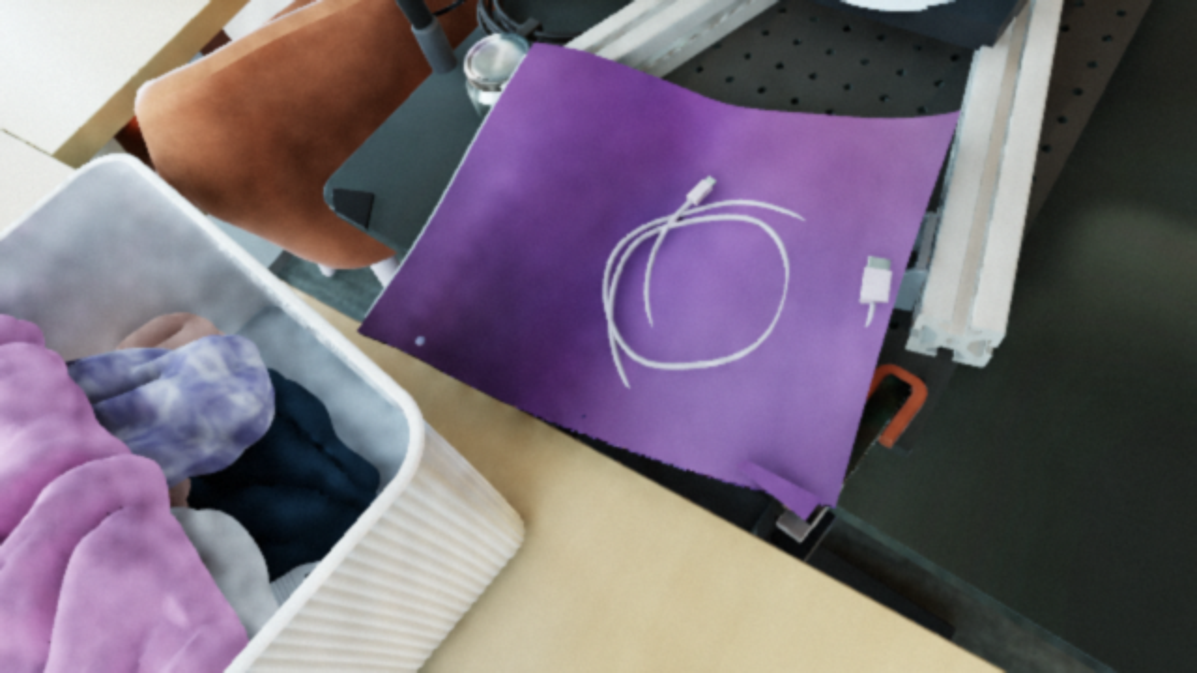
Query: What is the distance between the camera and the purple sheet located at (x=509, y=210) in mm? Leave out the unit.
Result: 434
Query: What is the distance between the camera and the white cable located at (x=702, y=187) in mm? Leave out the unit.
Result: 433
Query: How far are the white cable located at (x=702, y=187) and the purple sheet located at (x=509, y=210) from each other in mm? Leave out the unit.
Result: 118
Query: 600 mm of clearance, enough for the purple sheet located at (x=509, y=210)?
Result: yep
